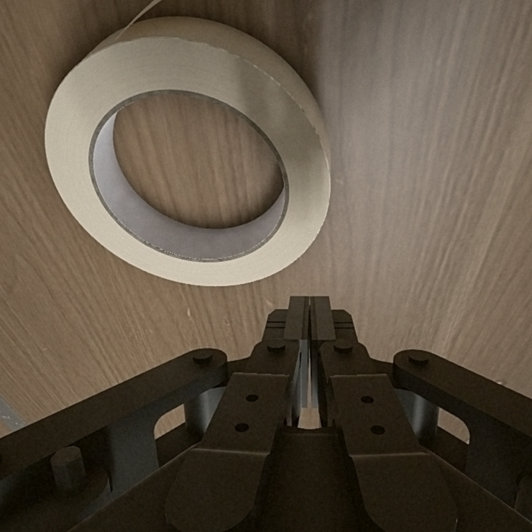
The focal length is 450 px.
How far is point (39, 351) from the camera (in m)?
0.322
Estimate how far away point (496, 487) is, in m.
0.091
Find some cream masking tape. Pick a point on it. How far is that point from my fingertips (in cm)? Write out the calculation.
Where the fingertips would meet: at (309, 329), depth ≈ 15.5 cm
Cream masking tape: at (136, 225), depth ≈ 21.0 cm
Forward = object depth - fingertip depth = 21.0 - 15.5 = 5.5 cm
Right of the fingertips ≈ -7.9 cm
Down from the fingertips ≈ -4.3 cm
Distance = √(forward² + right² + down²) = √(5.5² + (-7.9)² + (-4.3)²) = 10.5 cm
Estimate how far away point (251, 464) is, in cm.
6.6
